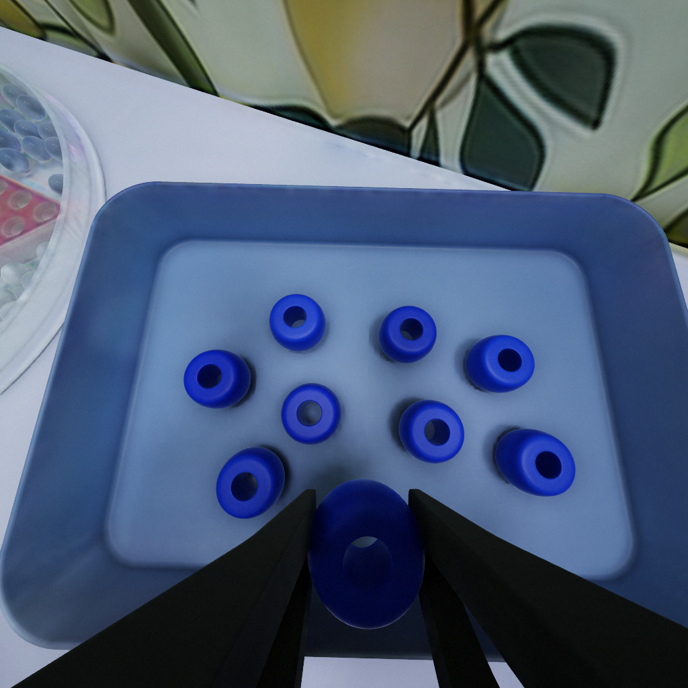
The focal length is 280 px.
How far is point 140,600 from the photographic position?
10.9cm

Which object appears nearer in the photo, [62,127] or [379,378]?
[379,378]

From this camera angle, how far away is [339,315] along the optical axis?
6.22 inches

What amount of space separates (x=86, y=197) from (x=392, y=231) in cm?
18.4

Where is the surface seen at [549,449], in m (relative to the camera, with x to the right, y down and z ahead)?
(0.088, 0.045, 0.122)

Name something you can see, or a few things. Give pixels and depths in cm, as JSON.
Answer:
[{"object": "blue bead", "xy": [371, 572], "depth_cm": 6.7}]

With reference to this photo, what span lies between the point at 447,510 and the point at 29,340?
0.214 metres

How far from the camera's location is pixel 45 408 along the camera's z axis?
0.110 meters

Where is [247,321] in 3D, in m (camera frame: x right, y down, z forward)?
(-0.054, -0.013, 0.157)

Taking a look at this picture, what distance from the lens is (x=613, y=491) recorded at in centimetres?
13.7

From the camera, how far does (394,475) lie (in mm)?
138

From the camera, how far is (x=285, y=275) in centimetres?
16.4

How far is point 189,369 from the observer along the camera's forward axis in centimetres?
12.9

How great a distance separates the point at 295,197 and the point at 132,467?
15.5 cm

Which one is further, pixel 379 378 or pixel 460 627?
pixel 379 378

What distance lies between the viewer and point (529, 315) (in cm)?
15.9

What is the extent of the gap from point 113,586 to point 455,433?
156 millimetres

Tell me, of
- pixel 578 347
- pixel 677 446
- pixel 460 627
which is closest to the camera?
pixel 460 627
